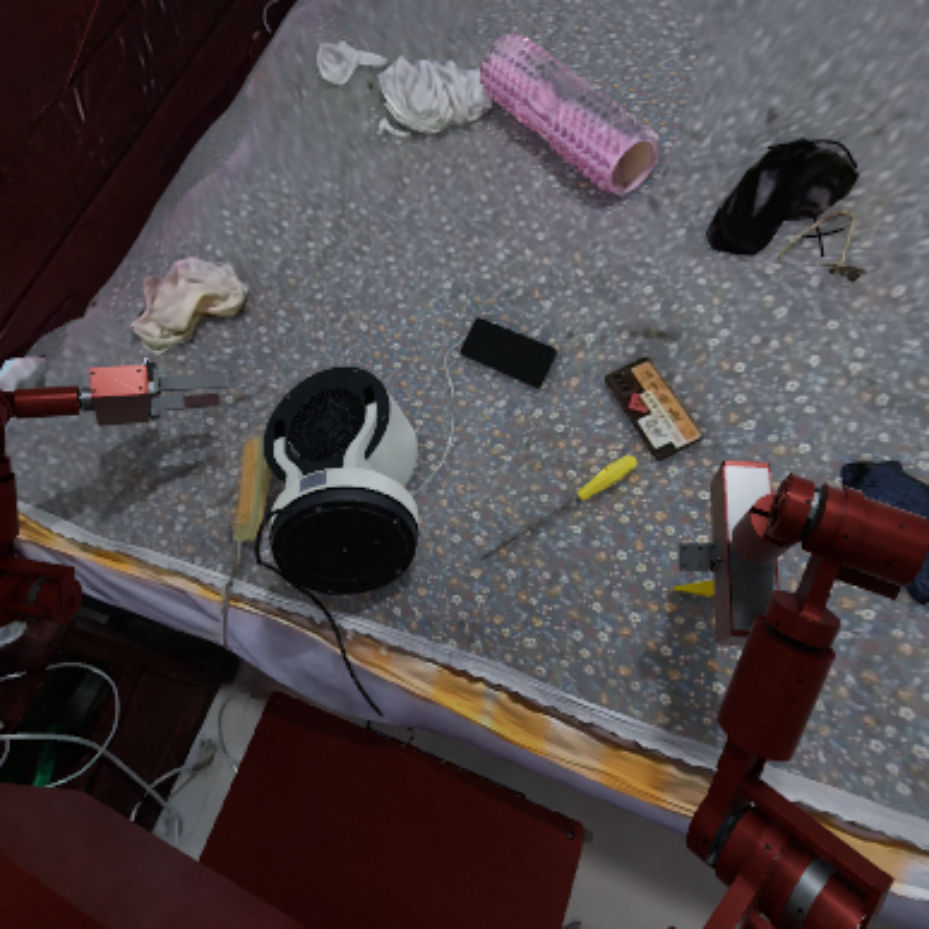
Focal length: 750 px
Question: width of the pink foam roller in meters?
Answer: 0.11 meters

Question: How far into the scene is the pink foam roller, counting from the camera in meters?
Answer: 1.30 meters

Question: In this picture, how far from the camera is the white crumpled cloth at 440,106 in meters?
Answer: 1.46 meters

